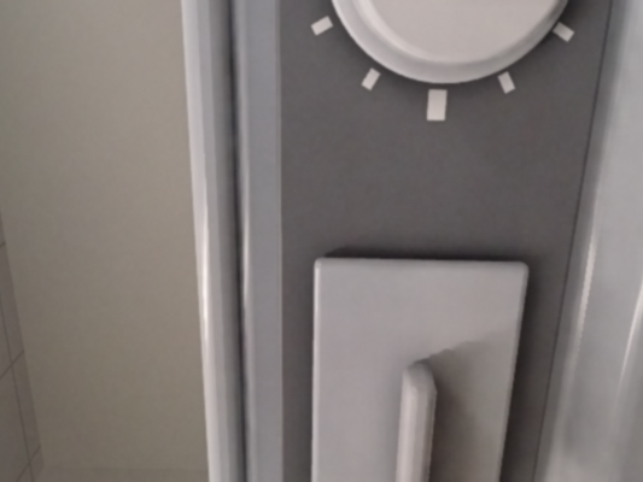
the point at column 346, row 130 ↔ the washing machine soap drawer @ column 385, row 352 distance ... 5.4cm
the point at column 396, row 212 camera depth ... 14.8cm
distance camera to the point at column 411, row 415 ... 14.9cm
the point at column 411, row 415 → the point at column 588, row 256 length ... 5.6cm
